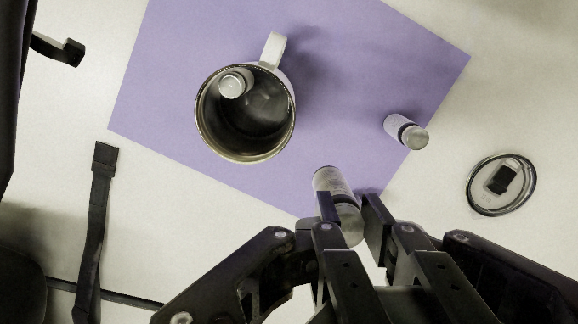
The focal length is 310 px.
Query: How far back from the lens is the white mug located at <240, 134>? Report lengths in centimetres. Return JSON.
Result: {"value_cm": 34.7}
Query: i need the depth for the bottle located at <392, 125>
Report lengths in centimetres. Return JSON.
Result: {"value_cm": 32.4}
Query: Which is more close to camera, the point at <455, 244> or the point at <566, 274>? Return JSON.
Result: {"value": "point at <455, 244>"}
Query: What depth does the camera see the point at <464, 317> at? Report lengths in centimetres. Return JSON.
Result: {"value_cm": 7.3}
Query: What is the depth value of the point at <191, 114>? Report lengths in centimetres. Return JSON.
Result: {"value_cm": 35.8}
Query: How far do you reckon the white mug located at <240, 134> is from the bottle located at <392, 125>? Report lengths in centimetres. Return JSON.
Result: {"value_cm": 16.4}
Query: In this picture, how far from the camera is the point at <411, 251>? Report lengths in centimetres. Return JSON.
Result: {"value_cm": 10.6}
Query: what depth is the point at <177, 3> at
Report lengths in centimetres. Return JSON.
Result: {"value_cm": 32.2}
